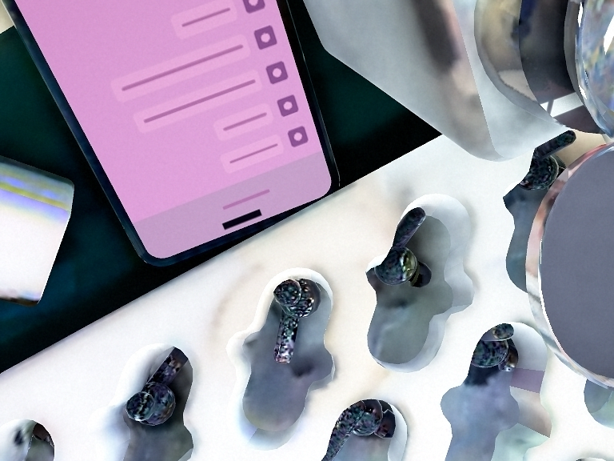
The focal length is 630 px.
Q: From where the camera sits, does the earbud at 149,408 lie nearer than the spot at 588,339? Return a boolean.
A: False
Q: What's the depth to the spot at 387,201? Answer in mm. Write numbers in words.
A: One hundred ninety-six millimetres.
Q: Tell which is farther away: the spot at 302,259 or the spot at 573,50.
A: The spot at 302,259.
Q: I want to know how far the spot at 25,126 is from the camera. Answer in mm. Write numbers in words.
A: One hundred ninety-seven millimetres.
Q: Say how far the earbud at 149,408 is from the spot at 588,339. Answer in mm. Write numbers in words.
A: One hundred fifty-seven millimetres.
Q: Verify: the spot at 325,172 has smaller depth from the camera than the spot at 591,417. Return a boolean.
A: False
